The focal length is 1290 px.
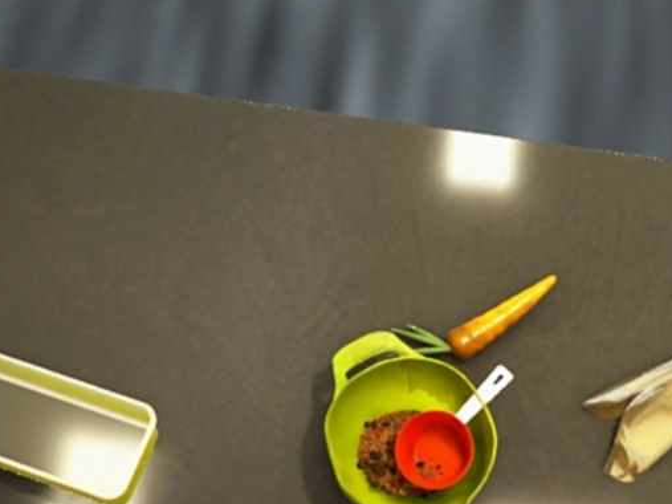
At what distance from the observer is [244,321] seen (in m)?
1.58

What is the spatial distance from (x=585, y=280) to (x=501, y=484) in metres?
0.28

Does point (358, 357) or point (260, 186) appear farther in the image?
point (260, 186)

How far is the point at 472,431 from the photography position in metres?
1.47

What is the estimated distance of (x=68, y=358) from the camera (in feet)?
5.12

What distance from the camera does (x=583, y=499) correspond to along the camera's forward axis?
57.60 inches

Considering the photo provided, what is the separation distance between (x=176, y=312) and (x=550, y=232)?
0.48 meters

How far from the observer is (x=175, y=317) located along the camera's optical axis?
1.58 meters

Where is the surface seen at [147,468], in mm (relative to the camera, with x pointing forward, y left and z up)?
(1494, 216, -249)

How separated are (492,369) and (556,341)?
8.6 cm

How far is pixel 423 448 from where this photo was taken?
1.46 metres

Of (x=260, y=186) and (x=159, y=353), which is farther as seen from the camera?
(x=260, y=186)

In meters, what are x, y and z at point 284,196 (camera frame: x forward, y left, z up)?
(1.656, 0.066, 0.071)

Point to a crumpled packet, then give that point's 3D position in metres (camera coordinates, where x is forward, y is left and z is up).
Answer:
[654, 393], at (1.489, -0.366, -0.162)

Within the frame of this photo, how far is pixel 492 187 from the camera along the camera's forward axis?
165.4cm

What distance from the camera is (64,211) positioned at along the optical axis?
165.5 cm

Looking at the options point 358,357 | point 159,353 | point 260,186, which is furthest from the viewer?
point 260,186

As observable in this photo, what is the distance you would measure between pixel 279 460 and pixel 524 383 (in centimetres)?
30.2

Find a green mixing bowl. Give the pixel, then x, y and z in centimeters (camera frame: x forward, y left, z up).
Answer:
[412,370], at (147.9, -8.8, -13.5)
